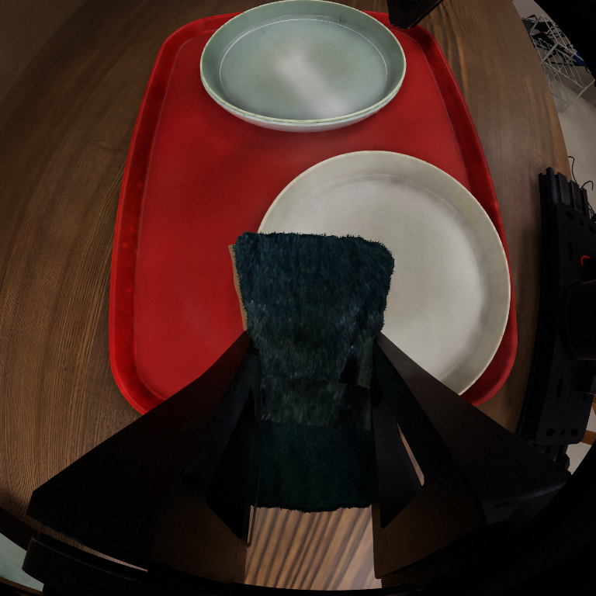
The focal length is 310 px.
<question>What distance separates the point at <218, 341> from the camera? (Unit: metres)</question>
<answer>0.205 m from the camera.</answer>
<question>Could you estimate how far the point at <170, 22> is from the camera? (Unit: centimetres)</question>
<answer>The depth is 25.7 cm.</answer>
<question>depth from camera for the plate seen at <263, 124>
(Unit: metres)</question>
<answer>It's about 0.208 m away.</answer>
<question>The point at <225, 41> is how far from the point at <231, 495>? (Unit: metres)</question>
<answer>Roughly 0.349 m in a straight line.</answer>
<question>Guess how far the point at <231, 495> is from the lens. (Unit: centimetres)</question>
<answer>Estimated at 7.1 cm.</answer>
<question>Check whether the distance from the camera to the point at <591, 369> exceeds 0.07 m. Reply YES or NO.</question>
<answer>YES</answer>
